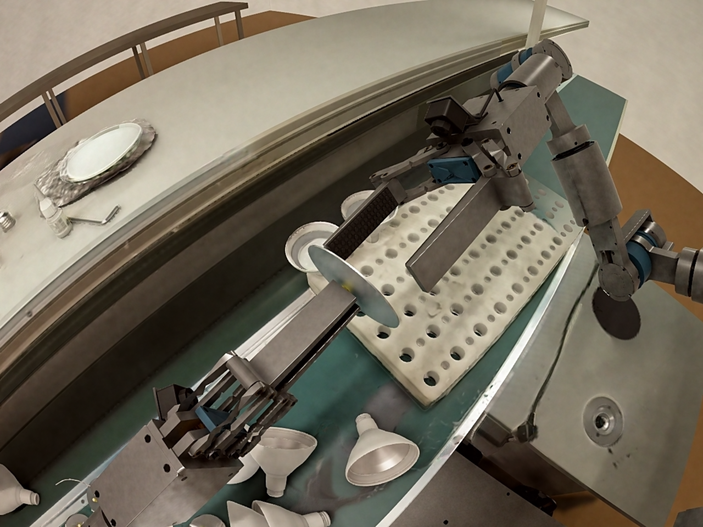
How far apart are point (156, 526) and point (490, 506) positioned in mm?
916

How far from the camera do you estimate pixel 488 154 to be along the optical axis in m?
0.23

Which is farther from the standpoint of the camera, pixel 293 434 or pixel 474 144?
pixel 293 434

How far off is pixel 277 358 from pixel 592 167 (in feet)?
1.32

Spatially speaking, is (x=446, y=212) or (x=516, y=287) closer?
(x=516, y=287)

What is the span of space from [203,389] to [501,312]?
0.64 m

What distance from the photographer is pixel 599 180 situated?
343 mm

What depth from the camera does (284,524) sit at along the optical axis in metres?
0.38

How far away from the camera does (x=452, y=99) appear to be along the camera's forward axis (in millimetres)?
233

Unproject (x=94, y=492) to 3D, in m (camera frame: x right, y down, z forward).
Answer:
(-0.171, 0.152, 0.152)

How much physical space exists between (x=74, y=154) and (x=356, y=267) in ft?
1.84

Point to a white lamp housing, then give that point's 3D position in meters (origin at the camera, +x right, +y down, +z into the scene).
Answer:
(279, 457), at (-0.103, 0.278, 0.440)

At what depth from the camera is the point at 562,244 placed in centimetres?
76.7

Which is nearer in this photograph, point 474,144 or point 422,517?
point 474,144

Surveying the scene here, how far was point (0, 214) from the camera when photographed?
0.985ft

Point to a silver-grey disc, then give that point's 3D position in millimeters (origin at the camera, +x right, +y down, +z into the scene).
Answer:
(336, 271), at (-10, 5, 223)

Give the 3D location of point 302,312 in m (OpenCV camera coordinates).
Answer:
(-0.032, 0.032, 0.226)

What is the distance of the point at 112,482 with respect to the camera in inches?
6.12

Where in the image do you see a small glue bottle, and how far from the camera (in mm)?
(46,206), 270 mm

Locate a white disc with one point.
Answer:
[113,147]

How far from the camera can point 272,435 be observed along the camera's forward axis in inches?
21.25
